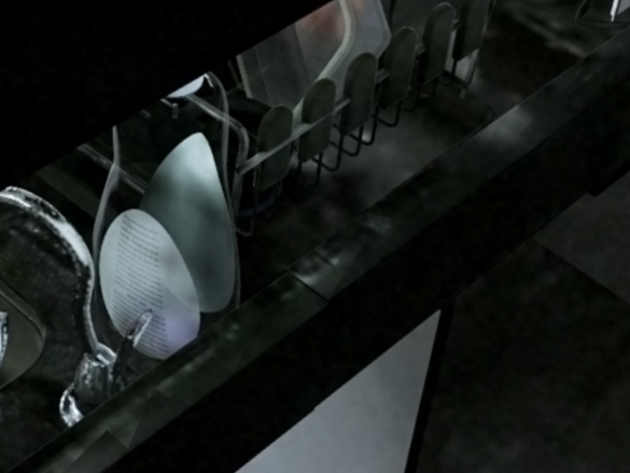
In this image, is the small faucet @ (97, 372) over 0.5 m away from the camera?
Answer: yes
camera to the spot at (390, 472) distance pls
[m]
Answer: 1.27 m
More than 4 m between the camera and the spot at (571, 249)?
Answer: no
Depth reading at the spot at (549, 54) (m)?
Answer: 1.31 m
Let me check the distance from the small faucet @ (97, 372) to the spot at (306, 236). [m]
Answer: 0.21 m
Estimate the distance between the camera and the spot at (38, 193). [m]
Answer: 1.14 m
